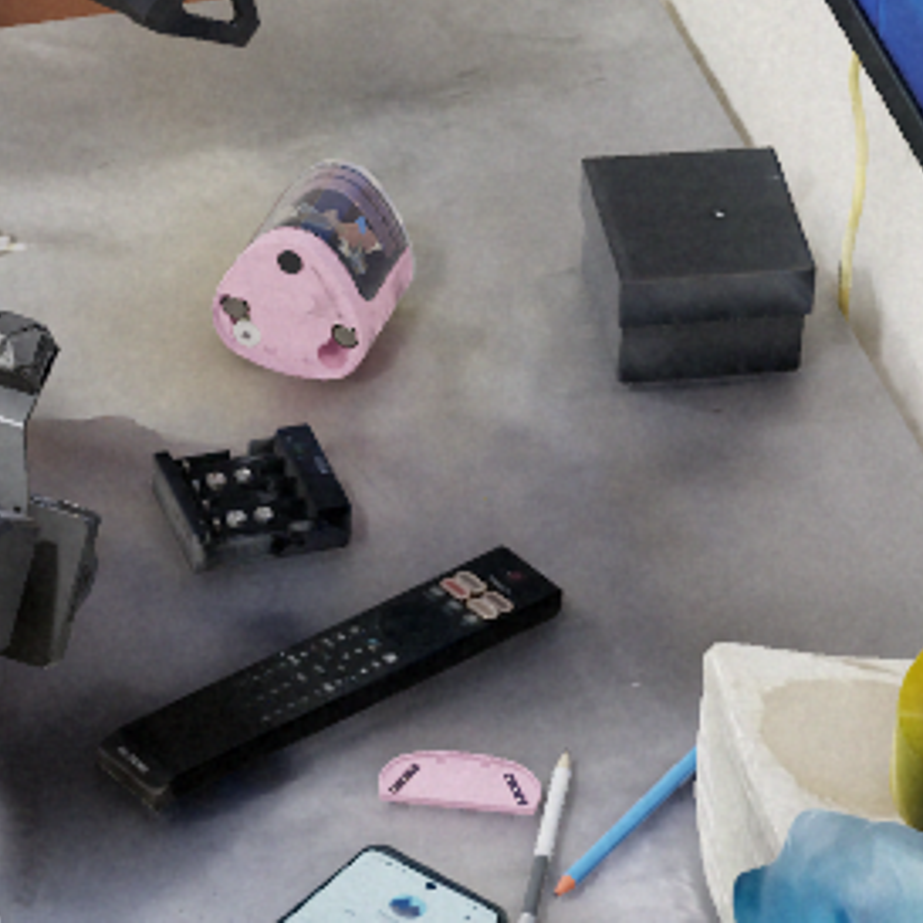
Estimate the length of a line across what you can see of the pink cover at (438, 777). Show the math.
Actual size: about 7.1 cm
Edges: (382, 772), (540, 788)
Size in pixels = sqrt((540 - 382)^2 + (788 - 772)^2) = 159 px
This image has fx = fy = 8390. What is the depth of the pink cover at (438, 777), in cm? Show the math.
Distance = focal length * actual size / size in pixels = 8390 * 7.1 / 159 = 374.6 cm
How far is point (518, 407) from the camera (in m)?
3.966
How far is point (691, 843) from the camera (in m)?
3.713
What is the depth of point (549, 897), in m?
3.676
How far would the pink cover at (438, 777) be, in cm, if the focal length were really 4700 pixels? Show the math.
Distance = focal length * actual size / size in pixels = 4700 * 7.1 / 159 = 209.9 cm
